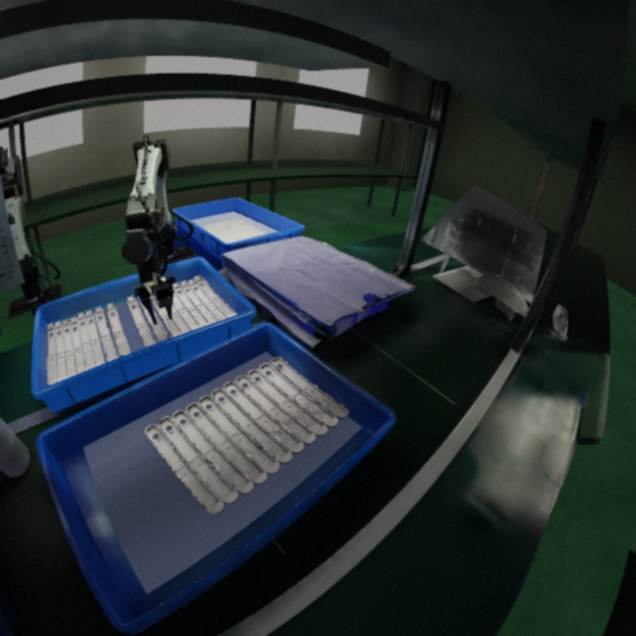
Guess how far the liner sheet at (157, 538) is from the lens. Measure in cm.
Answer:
34.9
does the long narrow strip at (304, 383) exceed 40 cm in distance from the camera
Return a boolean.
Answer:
True
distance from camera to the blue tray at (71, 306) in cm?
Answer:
71.3
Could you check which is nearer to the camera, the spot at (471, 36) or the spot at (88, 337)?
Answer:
spot at (471, 36)
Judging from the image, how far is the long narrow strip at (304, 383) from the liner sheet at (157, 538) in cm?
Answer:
42.6
